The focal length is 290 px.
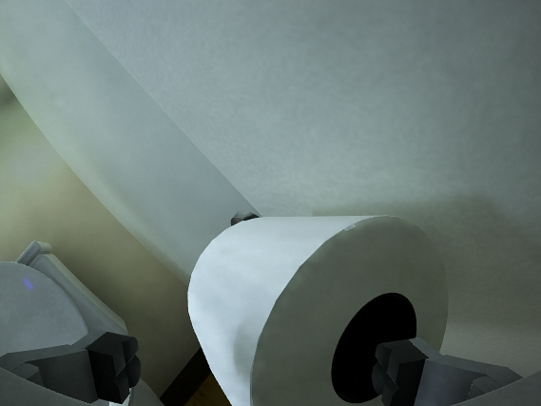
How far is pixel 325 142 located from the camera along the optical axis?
0.146m

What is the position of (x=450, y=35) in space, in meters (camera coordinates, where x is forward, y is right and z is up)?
(0.074, 0.060, 0.055)

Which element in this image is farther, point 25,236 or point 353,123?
point 25,236

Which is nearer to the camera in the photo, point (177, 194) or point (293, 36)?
point (293, 36)

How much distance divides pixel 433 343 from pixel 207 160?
0.664 ft

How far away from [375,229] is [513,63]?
0.077 meters

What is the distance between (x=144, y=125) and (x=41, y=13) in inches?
8.21

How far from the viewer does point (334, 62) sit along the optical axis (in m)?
0.109

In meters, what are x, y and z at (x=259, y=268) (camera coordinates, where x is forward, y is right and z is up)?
(0.102, -0.004, -0.023)

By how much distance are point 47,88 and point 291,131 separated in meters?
0.508

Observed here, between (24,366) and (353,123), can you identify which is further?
(353,123)

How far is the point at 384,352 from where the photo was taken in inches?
3.02

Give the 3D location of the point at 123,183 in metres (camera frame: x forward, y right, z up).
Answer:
(0.479, -0.264, 0.035)

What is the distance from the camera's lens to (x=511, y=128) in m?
0.081

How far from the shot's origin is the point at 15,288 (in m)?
0.547

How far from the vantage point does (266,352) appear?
0.256ft

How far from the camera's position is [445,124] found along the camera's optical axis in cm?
9.9

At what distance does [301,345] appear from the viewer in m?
0.083

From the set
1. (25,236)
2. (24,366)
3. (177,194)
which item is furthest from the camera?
(25,236)

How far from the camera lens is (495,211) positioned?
0.357 feet

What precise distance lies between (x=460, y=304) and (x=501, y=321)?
0.039 m

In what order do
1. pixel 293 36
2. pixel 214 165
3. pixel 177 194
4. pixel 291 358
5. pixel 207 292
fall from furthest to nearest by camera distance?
pixel 177 194
pixel 214 165
pixel 207 292
pixel 293 36
pixel 291 358

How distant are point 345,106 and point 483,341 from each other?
0.231 meters
